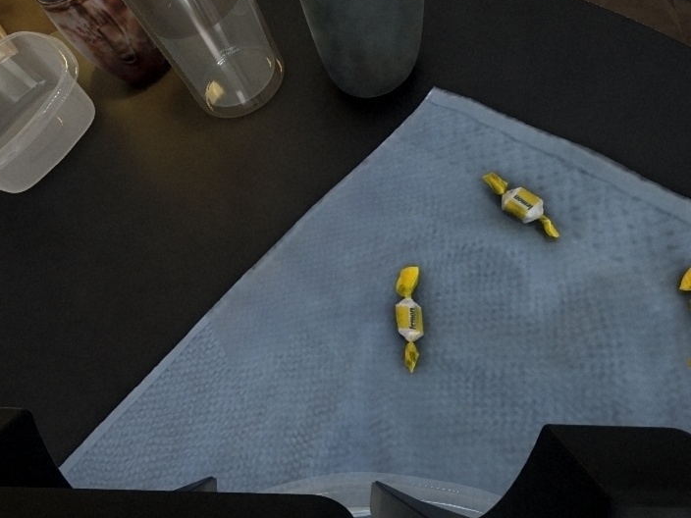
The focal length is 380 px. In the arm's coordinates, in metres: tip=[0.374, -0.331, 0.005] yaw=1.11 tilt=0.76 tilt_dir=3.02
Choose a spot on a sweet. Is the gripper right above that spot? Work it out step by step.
Sweet: pixel (409, 318)
Where the gripper would land: (316, 477)
Offset right in the image ≈ 0.044 m
Offset up in the image ≈ 0.076 m
Image right, in the arm's axes = (cos(yaw), sin(yaw)) = (cos(1.11), sin(1.11)) = (0.445, 0.896)
Image up, in the arm's axes = (-sin(yaw), cos(yaw)) = (-0.896, 0.445)
Move = offset right · image right + offset up · image up = 0.044 · (0.445, 0.896) + 0.076 · (-0.896, 0.445) = (-0.049, 0.073) m
Goal = tip + move = (0.374, -0.331) + (-0.049, 0.073) = (0.325, -0.258) m
Distance to move = √((-0.049)² + 0.073²) = 0.088 m
Lined up (within 0.02 m)? 0.088 ≥ 0.02, so no
